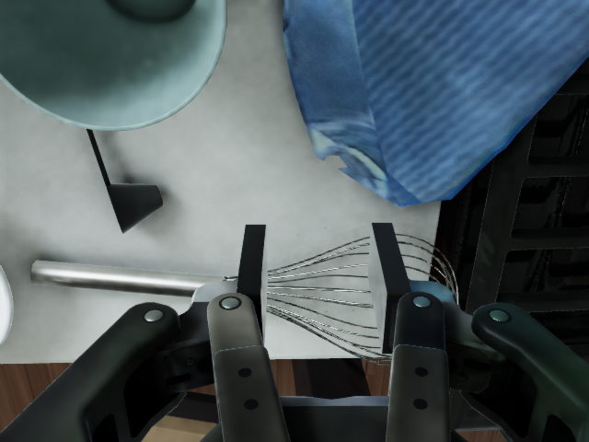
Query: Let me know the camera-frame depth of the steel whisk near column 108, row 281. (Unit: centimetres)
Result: 37.9 cm.
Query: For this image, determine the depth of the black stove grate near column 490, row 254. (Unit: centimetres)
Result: 37.5 cm.
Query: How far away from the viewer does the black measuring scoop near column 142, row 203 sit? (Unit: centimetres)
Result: 35.3 cm.
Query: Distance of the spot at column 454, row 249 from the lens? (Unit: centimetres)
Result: 41.9 cm.
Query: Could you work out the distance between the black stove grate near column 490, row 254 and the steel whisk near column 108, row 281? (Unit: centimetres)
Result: 24.6 cm.
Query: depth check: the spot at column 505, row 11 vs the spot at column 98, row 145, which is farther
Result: The spot at column 98, row 145.
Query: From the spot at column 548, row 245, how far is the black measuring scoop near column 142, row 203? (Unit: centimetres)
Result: 25.5 cm.
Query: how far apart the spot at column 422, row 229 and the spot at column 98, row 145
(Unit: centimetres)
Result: 21.8 cm.
